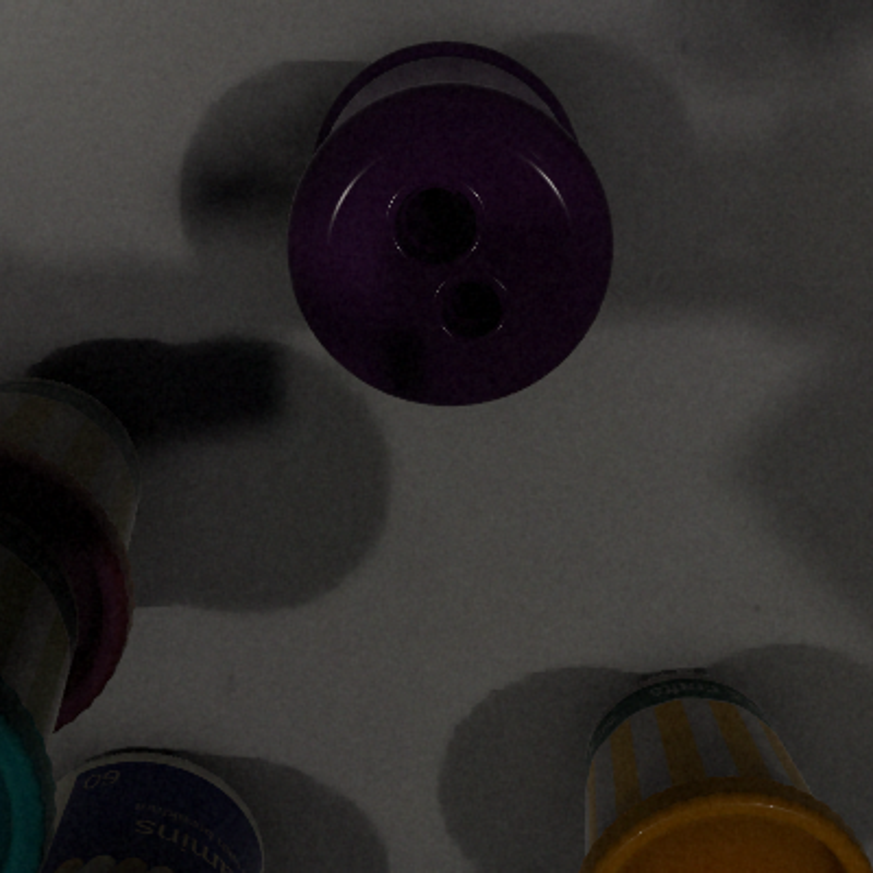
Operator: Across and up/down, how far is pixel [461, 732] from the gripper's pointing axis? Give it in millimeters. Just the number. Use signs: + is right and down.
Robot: [-4, 96]
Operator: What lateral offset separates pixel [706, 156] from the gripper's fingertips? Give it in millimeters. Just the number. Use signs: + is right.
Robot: 39
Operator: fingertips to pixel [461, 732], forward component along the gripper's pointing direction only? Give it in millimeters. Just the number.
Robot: 174
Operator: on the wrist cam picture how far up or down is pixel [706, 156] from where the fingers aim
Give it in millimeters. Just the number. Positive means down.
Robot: -16
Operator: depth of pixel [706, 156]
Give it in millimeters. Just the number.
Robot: 277
